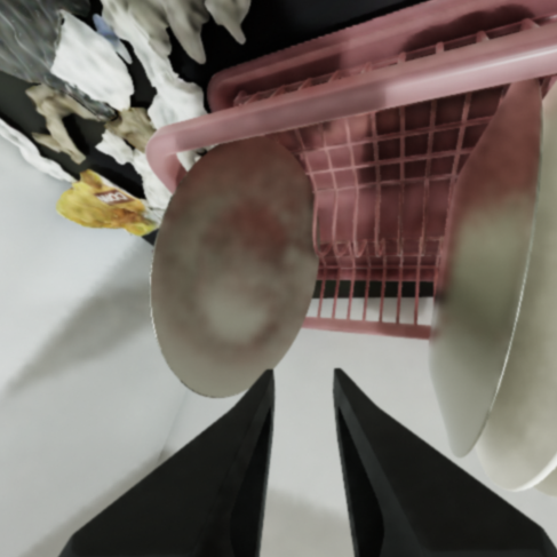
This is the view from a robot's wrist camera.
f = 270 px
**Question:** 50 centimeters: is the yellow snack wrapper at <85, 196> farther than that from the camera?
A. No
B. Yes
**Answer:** A. No

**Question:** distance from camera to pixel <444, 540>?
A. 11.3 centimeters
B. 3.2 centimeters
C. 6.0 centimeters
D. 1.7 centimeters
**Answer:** B. 3.2 centimeters

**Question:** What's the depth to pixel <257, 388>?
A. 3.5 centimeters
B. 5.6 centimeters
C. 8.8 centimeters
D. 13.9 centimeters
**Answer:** C. 8.8 centimeters

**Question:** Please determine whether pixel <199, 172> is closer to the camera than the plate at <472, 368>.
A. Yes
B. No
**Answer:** B. No

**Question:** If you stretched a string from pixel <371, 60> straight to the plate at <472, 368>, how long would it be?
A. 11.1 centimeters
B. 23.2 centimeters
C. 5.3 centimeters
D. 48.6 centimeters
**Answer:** B. 23.2 centimeters

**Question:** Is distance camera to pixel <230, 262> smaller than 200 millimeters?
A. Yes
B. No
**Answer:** B. No

